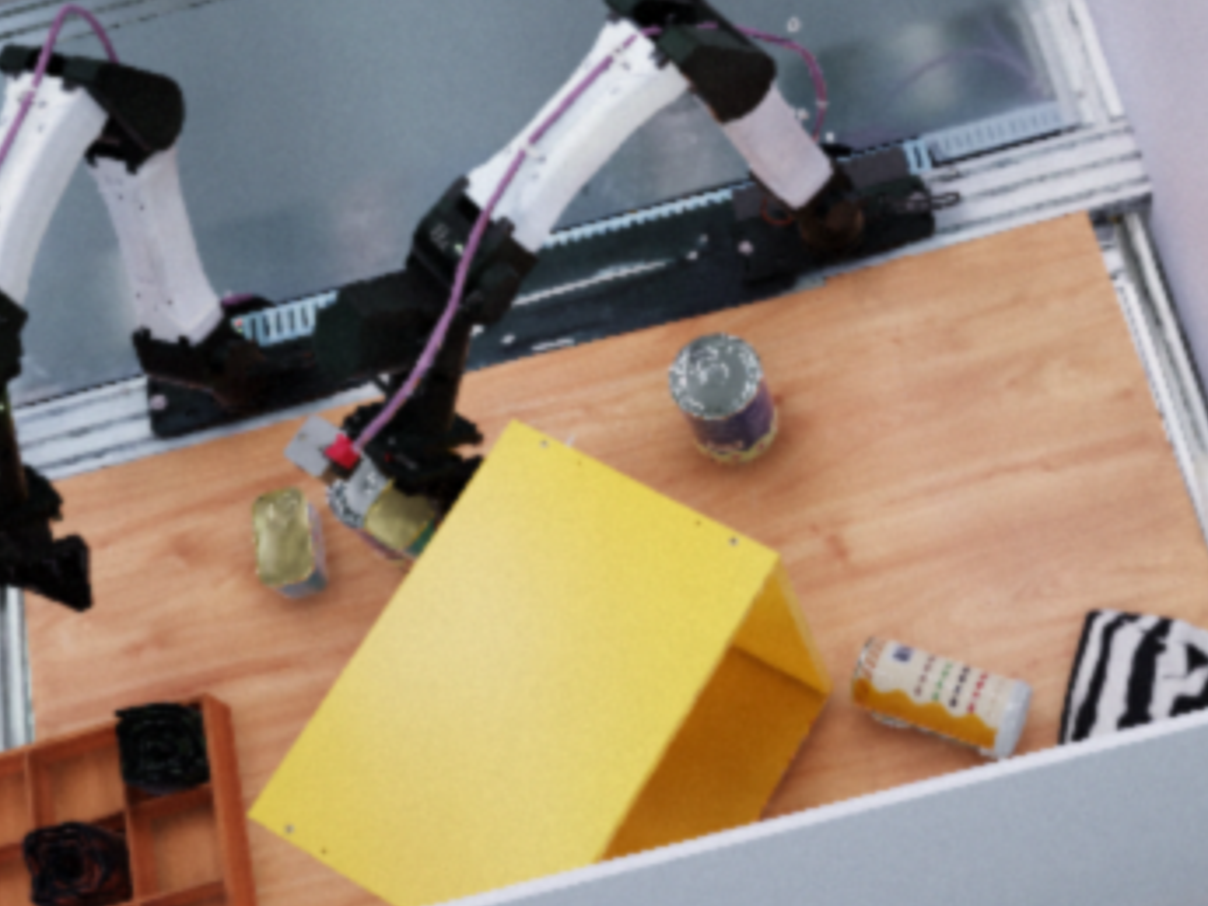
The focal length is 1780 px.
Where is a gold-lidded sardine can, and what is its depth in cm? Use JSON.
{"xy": [288, 575], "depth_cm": 166.7}
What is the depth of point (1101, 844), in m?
0.80
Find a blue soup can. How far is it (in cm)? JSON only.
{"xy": [726, 407], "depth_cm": 161.4}
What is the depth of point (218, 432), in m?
1.79
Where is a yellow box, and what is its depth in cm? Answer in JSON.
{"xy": [604, 715], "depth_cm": 126.7}
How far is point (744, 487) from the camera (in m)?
1.70
